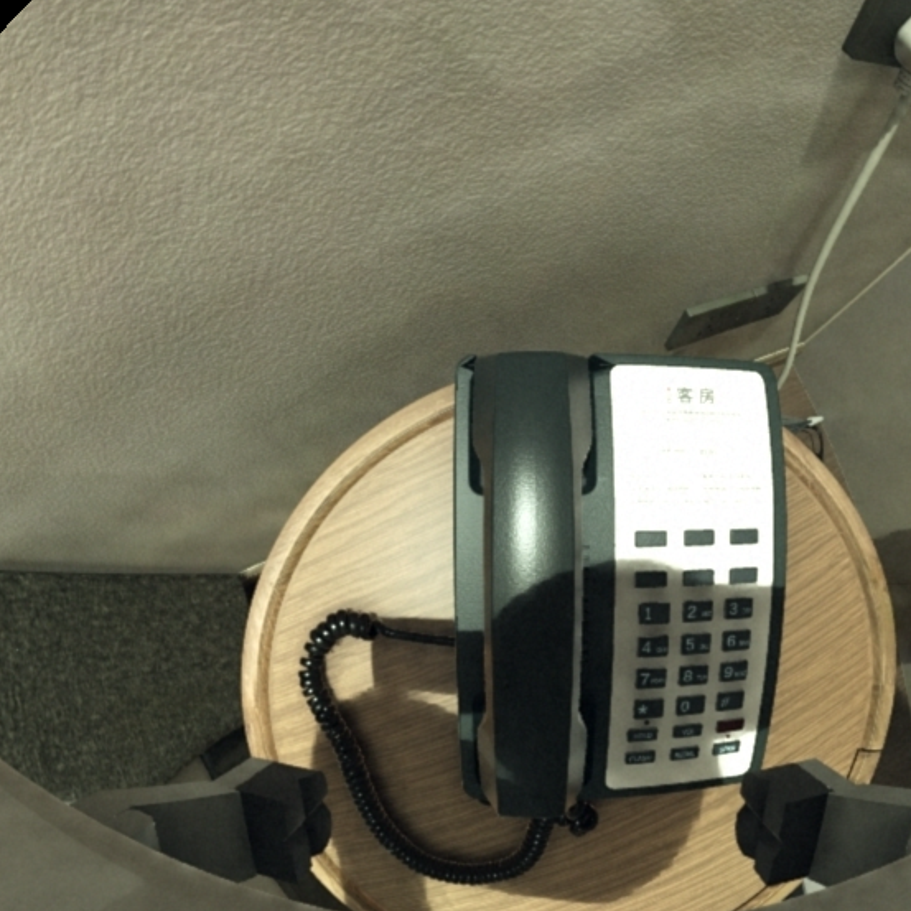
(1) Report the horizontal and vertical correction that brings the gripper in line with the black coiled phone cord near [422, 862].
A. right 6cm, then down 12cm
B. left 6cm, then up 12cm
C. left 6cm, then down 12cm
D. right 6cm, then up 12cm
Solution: C.
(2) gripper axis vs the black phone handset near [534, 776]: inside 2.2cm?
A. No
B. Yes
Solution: A.
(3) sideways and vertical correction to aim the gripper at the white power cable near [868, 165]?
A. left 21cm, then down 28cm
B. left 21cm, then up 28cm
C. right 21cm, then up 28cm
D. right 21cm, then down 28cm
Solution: C.
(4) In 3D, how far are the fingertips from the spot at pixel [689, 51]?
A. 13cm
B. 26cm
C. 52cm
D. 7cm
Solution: B.
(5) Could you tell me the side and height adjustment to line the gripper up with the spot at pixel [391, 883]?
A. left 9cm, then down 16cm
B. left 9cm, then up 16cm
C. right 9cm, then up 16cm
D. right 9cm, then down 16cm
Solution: A.
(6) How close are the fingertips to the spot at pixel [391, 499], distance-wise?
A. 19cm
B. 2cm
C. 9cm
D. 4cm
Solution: A.
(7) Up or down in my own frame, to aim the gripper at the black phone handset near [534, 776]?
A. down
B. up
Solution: A.
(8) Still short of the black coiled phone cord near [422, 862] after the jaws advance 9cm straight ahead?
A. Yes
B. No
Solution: A.
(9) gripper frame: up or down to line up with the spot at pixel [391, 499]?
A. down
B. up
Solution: B.
